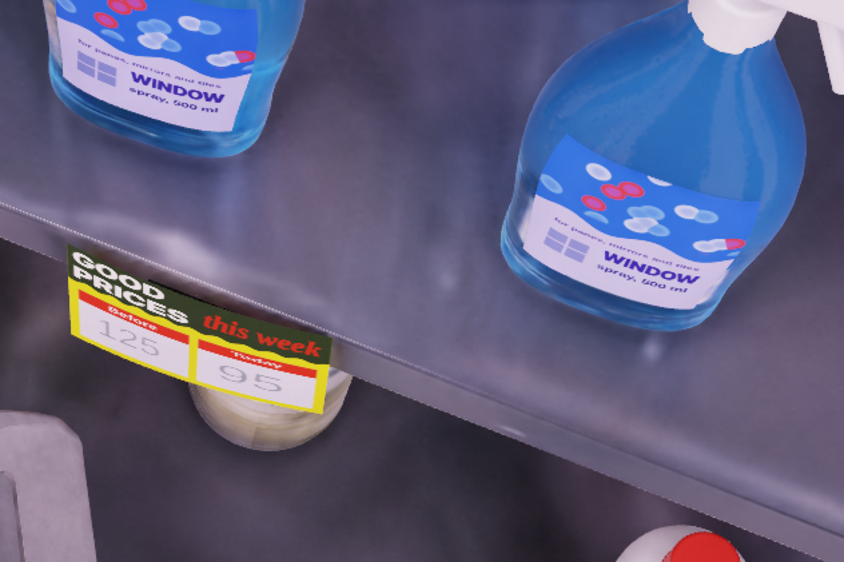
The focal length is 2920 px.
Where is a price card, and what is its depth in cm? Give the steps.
Position in the image: (111, 323)
Endpoints: (69, 292), (327, 383)
Apparent size = sqrt((327 - 69)^2 + (383 - 292)^2) = 274 px
Physical size: about 10.1 cm
Distance from the camera = focal length * physical size / apparent size = 2920 * 10.1 / 274 = 107.6 cm
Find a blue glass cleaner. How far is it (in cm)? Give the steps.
Position in the image: (688, 187)
Endpoints: (531, 112), (786, 219)
Apparent size = sqrt((786 - 531)^2 + (219 - 112)^2) = 277 px
Physical size: about 9.0 cm
Distance from the camera = focal length * physical size / apparent size = 2920 * 9.0 / 277 = 94.9 cm
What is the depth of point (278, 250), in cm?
106.0
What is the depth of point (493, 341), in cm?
105.3
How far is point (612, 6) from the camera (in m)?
1.099
